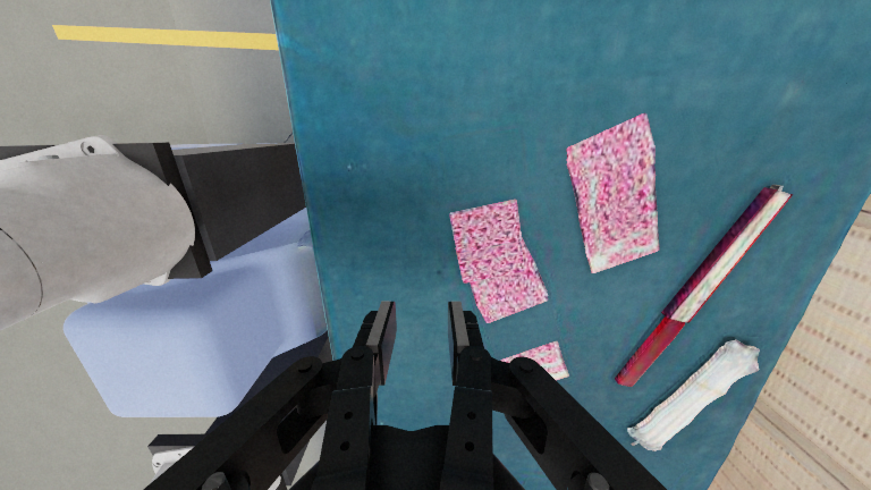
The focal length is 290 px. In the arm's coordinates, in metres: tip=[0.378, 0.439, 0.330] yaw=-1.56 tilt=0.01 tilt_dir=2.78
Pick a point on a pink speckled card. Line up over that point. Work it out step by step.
Pink speckled card: pixel (465, 231)
Spot straight below the gripper: (430, 209)
Error right in the picture ≈ 0.046 m
Error up in the picture ≈ -0.029 m
Picture right, in the arm's axes = (cos(yaw), sin(yaw)) = (cos(-1.56), sin(-1.56)) = (0.011, -1.000)
Picture up, in the arm's axes = (-sin(yaw), cos(yaw)) = (1.000, 0.011)
Move = error right × picture right + error up × picture up = 0.046 × (0.011, -1.000) + (-0.029) × (1.000, 0.011) = (-0.028, -0.046) m
Target = tip + move = (0.378, 0.439) + (-0.028, -0.046) = (0.350, 0.393) m
Distance to move = √((-0.028)² + (-0.046)²) = 0.054 m
Lined up already (within 0.02 m)? 0.054 ≥ 0.02, so no
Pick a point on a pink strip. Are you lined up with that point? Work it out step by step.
Pink strip: pixel (527, 293)
Spot straight below the gripper: (430, 209)
Error right in the picture ≈ 0.138 m
Error up in the picture ≈ -0.121 m
Picture right, in the arm's axes = (cos(yaw), sin(yaw)) = (cos(-1.56), sin(-1.56)) = (0.011, -1.000)
Picture up, in the arm's axes = (-sin(yaw), cos(yaw)) = (1.000, 0.011)
Move = error right × picture right + error up × picture up = 0.138 × (0.011, -1.000) + (-0.121) × (1.000, 0.011) = (-0.119, -0.139) m
Target = tip + move = (0.378, 0.439) + (-0.119, -0.139) = (0.259, 0.300) m
Distance to move = √((-0.119)² + (-0.139)²) = 0.183 m
Lined up (within 0.02 m)? 0.183 ≥ 0.02, so no
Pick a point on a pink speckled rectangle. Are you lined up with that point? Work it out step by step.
Pink speckled rectangle: pixel (597, 175)
Spot straight below the gripper: (430, 209)
Error right in the picture ≈ 0.201 m
Error up in the picture ≈ 0.043 m
Picture right, in the arm's axes = (cos(yaw), sin(yaw)) = (cos(-1.56), sin(-1.56)) = (0.011, -1.000)
Picture up, in the arm's axes = (-sin(yaw), cos(yaw)) = (1.000, 0.011)
Move = error right × picture right + error up × picture up = 0.201 × (0.011, -1.000) + 0.043 × (1.000, 0.011) = (0.045, -0.201) m
Target = tip + move = (0.378, 0.439) + (0.045, -0.201) = (0.423, 0.238) m
Distance to move = √(0.045² + (-0.201)²) = 0.206 m
Lined up (within 0.02 m)? 0.206 ≥ 0.02, so no
